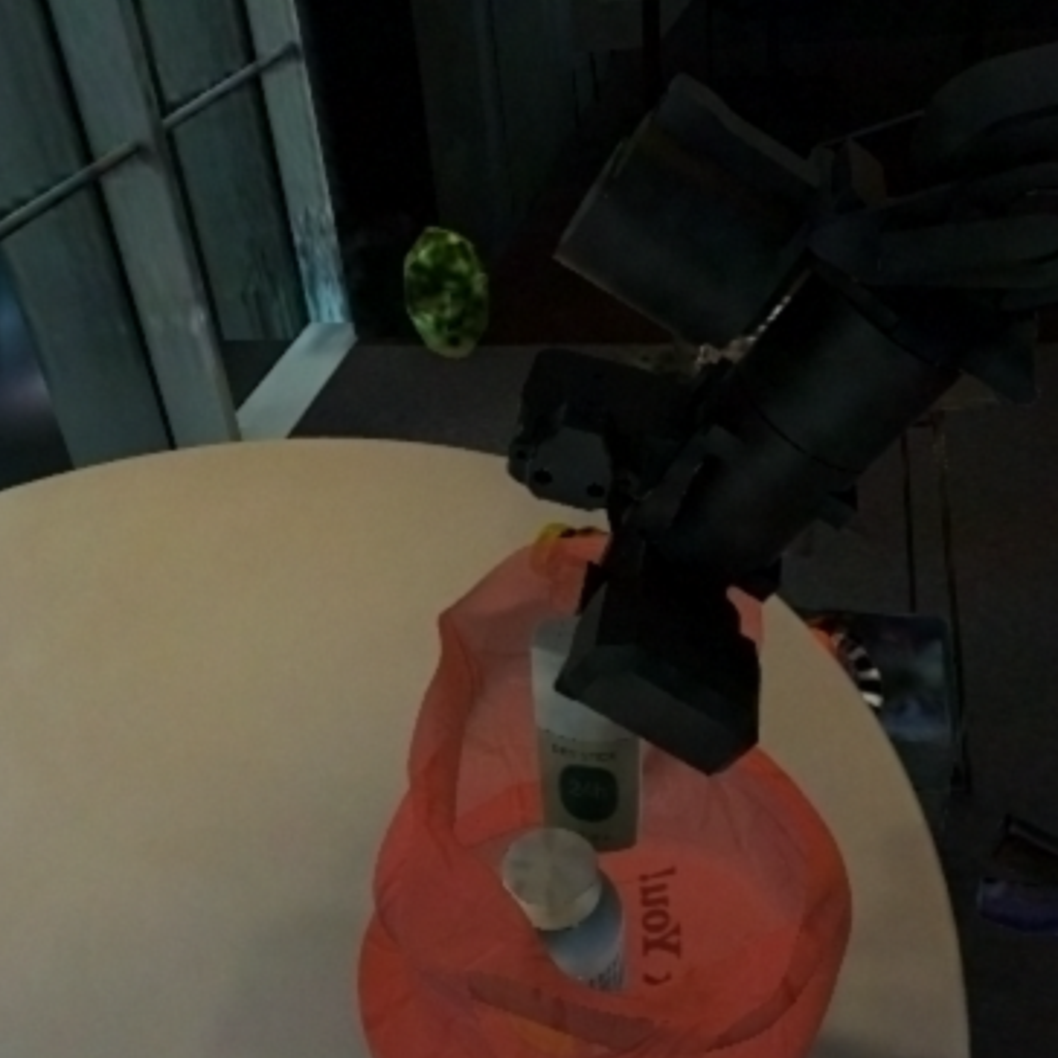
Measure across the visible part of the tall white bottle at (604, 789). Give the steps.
Real span ≈ 4.5 cm
Opposite edges: (541, 789), (641, 789)
Apparent span = 641 - 541 = 100 px
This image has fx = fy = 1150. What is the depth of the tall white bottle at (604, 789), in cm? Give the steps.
Depth = focal length * real span / apparent span = 1150 * 4.5 / 100 = 51.8 cm
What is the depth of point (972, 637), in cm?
222.3
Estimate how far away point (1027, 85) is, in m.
0.314
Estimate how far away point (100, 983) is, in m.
0.563
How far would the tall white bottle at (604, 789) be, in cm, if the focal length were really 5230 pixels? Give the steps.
Depth = focal length * real span / apparent span = 5230 * 4.5 / 100 = 235.3 cm
